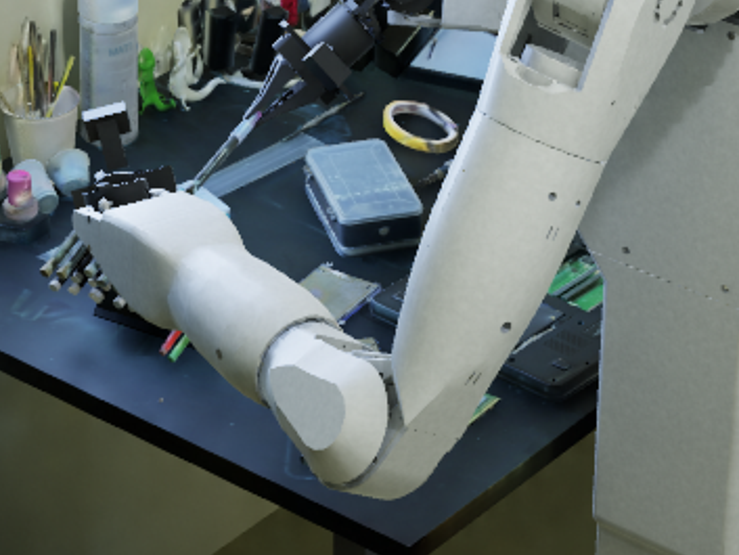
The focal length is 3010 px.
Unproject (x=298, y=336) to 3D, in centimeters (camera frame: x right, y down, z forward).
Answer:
(-6.1, 5.0, 256.7)

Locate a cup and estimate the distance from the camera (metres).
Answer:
(45, 130), 3.312 metres

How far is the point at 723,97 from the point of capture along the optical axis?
2561mm

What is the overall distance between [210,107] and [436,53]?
28.6 cm

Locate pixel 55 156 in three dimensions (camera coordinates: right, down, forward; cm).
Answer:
(-34.7, -13.4, 332.6)

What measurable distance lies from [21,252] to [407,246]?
0.415 meters

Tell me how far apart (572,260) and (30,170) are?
60.4 centimetres

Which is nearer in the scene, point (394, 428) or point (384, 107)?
point (394, 428)

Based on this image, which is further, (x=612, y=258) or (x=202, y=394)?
(x=202, y=394)

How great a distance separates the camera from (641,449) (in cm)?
279.3

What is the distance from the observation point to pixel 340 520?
2.831 m

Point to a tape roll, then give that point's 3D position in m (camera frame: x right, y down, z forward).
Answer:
(438, 116), at (0.079, -0.185, 3.467)

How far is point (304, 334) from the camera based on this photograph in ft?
8.419

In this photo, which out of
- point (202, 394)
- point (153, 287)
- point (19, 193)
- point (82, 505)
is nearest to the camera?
point (153, 287)

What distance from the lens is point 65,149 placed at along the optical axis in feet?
10.969

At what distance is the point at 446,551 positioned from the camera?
4.034m

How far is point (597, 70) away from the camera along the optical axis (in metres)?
2.371

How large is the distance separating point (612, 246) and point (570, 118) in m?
0.348

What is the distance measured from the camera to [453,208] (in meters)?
2.421

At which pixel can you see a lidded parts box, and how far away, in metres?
(369, 189), 3.257 metres
